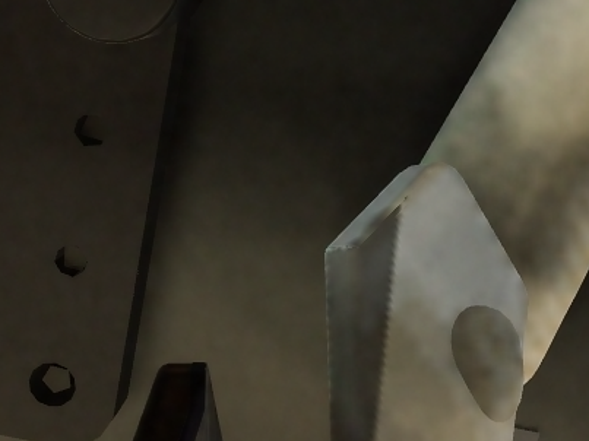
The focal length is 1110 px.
Prompt: What distance is there between the spot at 227,313 and the handheld controller located at 490,304? Answer in millimeters.
Response: 73 mm.

Prompt: Could you work out the distance between the spot at 146,158 and the spot at 323,339? Answer in millimeters.
Response: 51 mm.

Prompt: How far from the camera would you say the spot at 266,348 is? Answer in millimeters.
Response: 227 mm.

Prompt: Give me the depth of the handheld controller located at 490,304. Answer in millimeters.
Response: 168 mm.

Prompt: depth of the spot at 227,313
Answer in millimeters.
Response: 227 mm.

Prompt: Estimate the camera's range to the spot at 323,339. Answer in millimeters.
Response: 225 mm.

Prompt: which is deeper the spot at 412,396 or the spot at 316,5
Response: The spot at 316,5.

Prompt: Guess how far the spot at 370,257 is from the lens. Answer in millimeters.
Response: 152 mm.

